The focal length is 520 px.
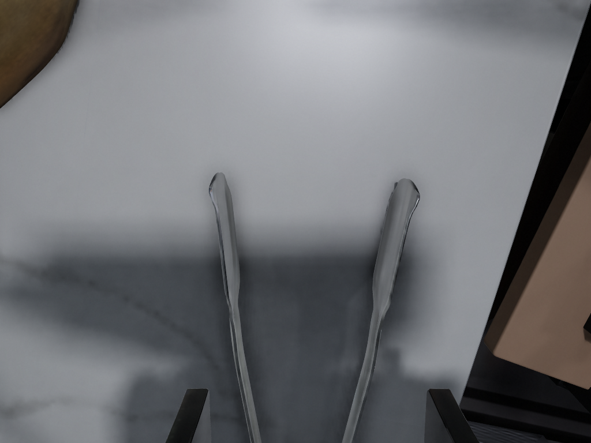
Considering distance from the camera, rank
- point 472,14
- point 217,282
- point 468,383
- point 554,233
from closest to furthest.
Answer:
1. point 472,14
2. point 217,282
3. point 554,233
4. point 468,383

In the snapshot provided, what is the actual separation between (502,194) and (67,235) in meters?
0.183

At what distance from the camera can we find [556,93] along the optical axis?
0.670 ft

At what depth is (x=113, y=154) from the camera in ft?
0.690

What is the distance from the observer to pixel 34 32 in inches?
7.65

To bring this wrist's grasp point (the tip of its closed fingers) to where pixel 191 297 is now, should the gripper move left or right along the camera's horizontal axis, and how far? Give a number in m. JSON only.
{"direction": "left", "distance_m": 0.052}

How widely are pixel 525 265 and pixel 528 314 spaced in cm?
4.1

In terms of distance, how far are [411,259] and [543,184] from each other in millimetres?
319

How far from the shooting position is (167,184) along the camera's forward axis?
8.38 inches

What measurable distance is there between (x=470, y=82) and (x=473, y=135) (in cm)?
2.1

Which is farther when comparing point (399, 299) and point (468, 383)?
point (468, 383)

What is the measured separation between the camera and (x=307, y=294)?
223 millimetres

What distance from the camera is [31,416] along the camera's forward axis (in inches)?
9.34

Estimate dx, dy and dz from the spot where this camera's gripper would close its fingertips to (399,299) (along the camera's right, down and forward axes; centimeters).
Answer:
(3.8, -2.8, 4.6)

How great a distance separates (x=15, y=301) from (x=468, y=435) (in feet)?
0.623

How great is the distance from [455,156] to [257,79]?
0.086 m

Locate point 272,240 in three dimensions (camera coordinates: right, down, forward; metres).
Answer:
(-0.010, 0.008, 0.218)

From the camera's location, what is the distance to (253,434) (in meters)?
0.215

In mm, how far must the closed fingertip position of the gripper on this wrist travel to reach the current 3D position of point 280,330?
53

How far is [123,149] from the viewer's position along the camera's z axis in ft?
0.688

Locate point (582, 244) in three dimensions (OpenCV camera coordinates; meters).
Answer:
(0.234, 0.019, 0.421)

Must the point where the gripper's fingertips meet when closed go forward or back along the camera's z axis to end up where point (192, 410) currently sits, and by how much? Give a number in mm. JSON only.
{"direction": "back", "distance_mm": 24}

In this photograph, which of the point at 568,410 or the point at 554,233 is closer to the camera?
the point at 554,233

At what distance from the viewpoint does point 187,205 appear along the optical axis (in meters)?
0.215

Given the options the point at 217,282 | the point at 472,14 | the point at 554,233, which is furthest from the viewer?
the point at 554,233

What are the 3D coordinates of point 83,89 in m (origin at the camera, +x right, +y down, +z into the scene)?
(-0.084, -0.052, 0.204)

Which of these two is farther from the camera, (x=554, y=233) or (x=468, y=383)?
(x=468, y=383)
